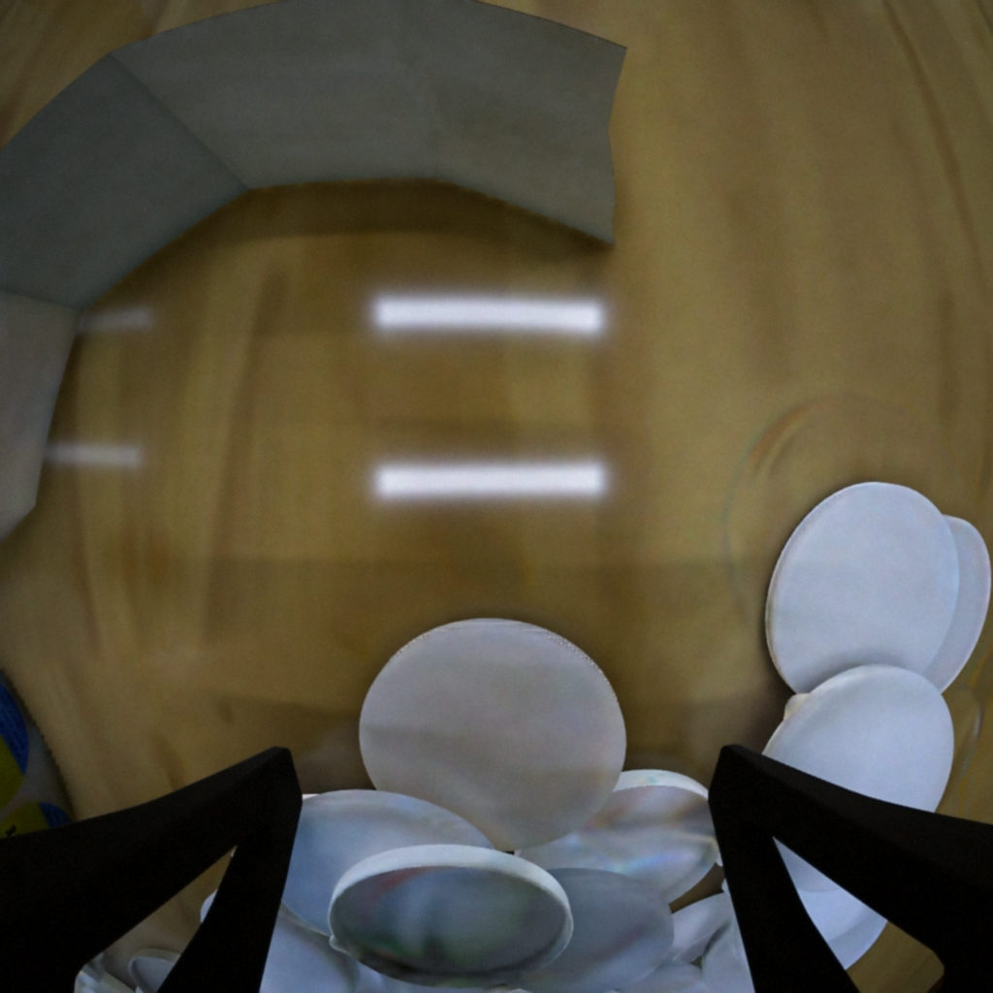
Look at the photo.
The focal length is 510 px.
Is the white lid near (544, 717) less than 4 cm away from the gripper tips or not? True or false? True.
Am I to the right of point (188, 777), meaning I should slide left? True or false? True.
Can you tell me the distance from the gripper's fingers to point (705, 84)? 15.5 cm.
From the wrist camera's point of view, how high or low is point (188, 777) relative to the gripper's aim? 2.8 cm down.
How far off is point (881, 285) from the fingertips in each gripper direction? 9.2 cm to the right; 9.7 cm up; 3.4 cm forward.
How far must the jaws travel forward to reach the level of point (188, 777)? 1.9 cm.
